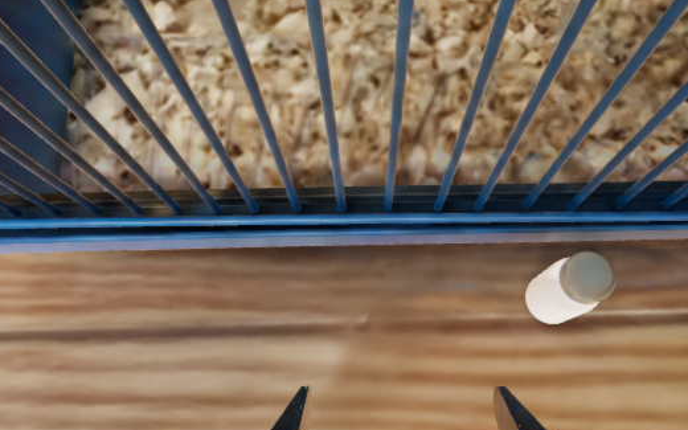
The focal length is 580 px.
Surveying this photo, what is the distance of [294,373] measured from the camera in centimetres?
25.7

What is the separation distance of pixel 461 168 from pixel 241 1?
13.7 cm

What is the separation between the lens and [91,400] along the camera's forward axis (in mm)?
258

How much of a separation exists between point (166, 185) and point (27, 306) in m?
0.087

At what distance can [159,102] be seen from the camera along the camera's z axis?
0.276 m

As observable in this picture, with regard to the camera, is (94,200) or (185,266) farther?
(185,266)

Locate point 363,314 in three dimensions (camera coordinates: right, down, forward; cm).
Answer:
(0.9, 4.5, 26.4)

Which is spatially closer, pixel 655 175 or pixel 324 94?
pixel 324 94

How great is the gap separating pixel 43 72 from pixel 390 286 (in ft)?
0.607

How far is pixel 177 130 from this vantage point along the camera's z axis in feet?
0.883

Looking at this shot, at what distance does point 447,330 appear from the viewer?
0.260 m

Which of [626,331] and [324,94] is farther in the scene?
[626,331]

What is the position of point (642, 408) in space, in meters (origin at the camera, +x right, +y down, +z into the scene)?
(0.130, 0.084, 0.245)

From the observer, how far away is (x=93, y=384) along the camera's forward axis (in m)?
0.260

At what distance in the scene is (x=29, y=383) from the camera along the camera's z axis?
262 mm

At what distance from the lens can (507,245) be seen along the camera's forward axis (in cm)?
27.0

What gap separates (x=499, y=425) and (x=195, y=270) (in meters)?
0.175
